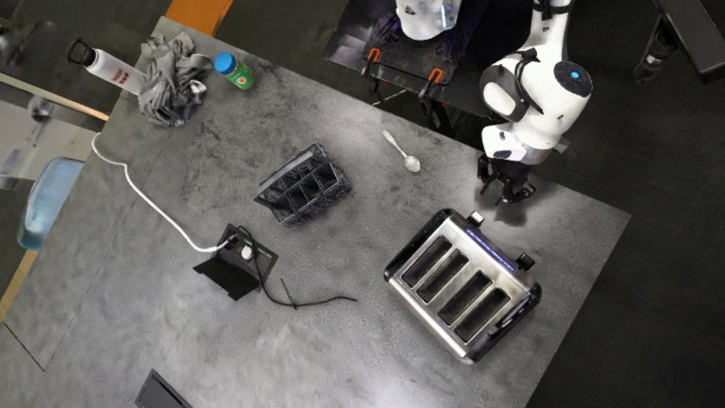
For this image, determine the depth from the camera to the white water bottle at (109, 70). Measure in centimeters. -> around 132.6 cm
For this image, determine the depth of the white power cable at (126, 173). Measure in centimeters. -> around 141.9 cm
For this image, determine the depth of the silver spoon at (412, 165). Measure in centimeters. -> around 106.9 cm
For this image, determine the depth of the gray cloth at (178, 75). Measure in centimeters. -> around 134.7 cm
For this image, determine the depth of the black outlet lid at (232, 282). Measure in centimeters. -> around 116.1 cm
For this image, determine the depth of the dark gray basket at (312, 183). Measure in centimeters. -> around 110.4 cm
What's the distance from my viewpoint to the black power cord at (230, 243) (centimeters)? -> around 123.6 cm
